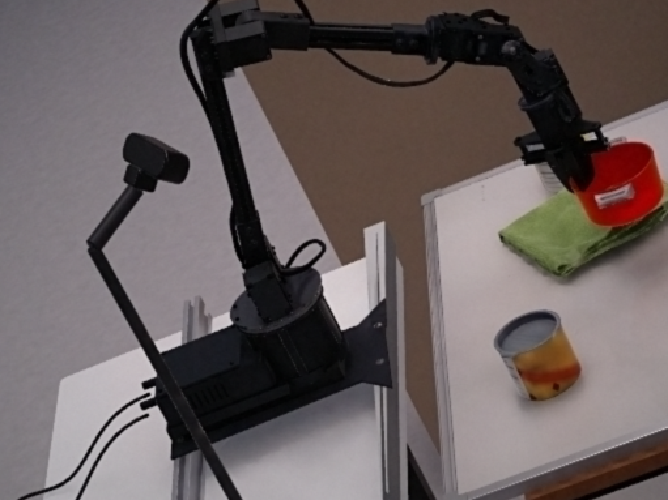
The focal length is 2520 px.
Looking at the point at (481, 180) and the grey topped can seen at (554, 364), what sits nearer the lens is the grey topped can seen at (554, 364).
The point at (178, 178) sits 2.25 m from the camera.
Seen from the camera, the red pot seen at (618, 200) lies at a depth of 2.43 m.
